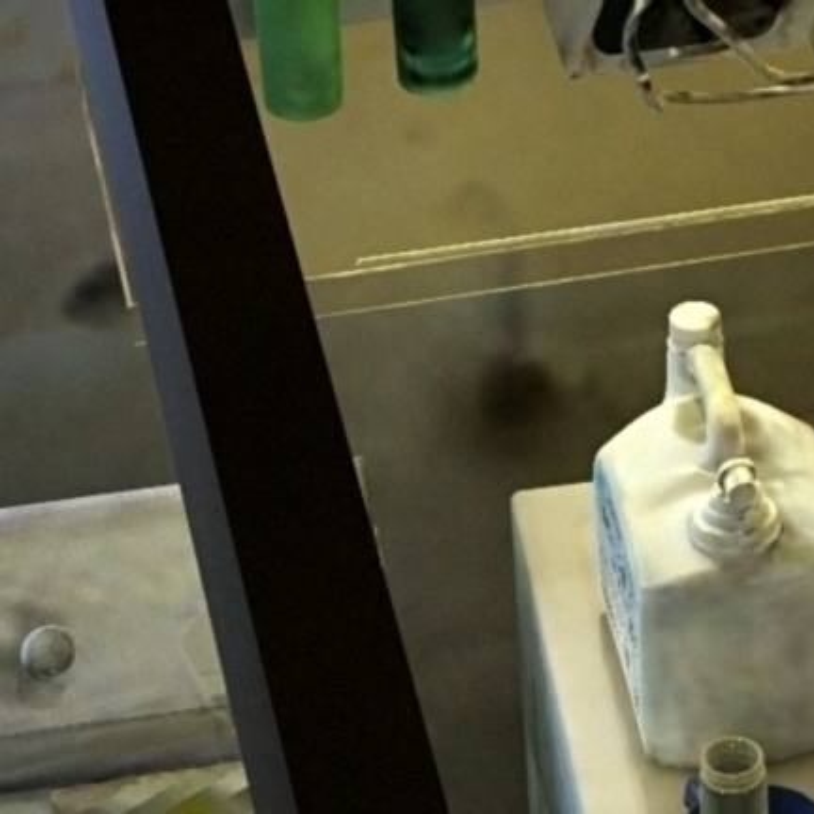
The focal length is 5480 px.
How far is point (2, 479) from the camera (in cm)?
443.1
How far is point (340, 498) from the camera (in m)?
1.797
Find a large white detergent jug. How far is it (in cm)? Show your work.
Pixel: (775, 632)
Edge pixels: (683, 361), (769, 760)
Size in the image = √((769 − 683)² + (760 − 361)²) = 408 px
Real size ≈ 29.4 cm
Depth = focal length × real size ÷ size in the image = 5480 × 29.4 ÷ 408 = 394.9 cm
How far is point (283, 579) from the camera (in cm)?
176.5
